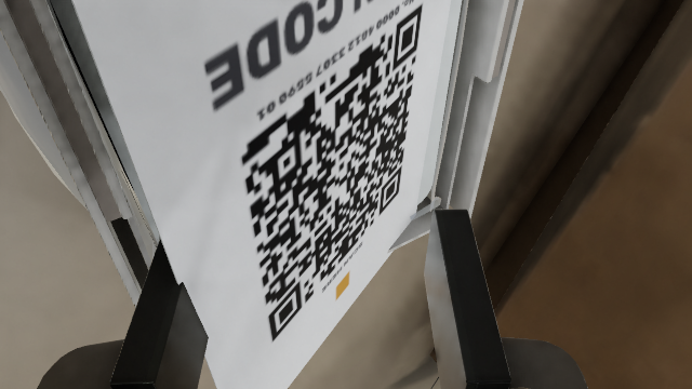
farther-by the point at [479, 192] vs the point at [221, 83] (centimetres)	27.7
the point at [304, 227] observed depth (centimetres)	12.3
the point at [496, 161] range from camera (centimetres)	34.2
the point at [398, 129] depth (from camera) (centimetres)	15.0
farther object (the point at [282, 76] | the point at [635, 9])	point at [635, 9]
